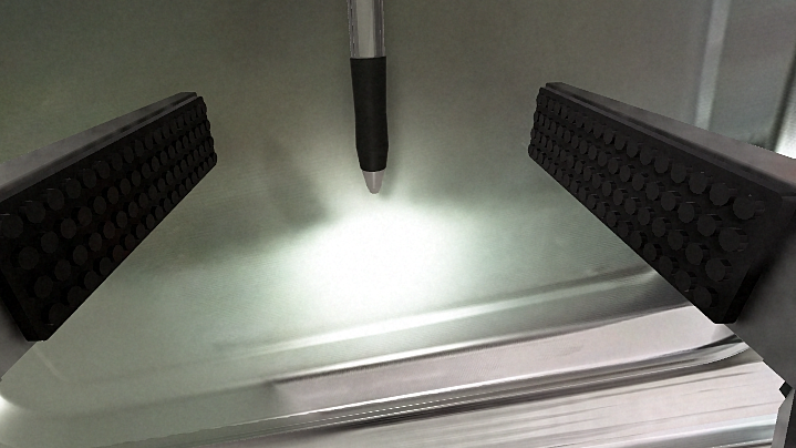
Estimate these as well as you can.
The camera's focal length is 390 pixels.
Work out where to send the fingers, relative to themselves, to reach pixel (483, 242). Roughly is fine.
Pixel (483, 242) is 0.05m right, 0.06m down and 0.01m forward.

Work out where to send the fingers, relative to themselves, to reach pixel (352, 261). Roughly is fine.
Pixel (352, 261) is 0.01m left, 0.07m down and 0.01m forward.

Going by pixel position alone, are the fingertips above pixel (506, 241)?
Yes.

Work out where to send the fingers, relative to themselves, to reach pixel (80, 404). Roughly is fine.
Pixel (80, 404) is 0.15m left, 0.16m down and 0.01m forward.

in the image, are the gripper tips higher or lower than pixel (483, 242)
The gripper tips are higher in the image.

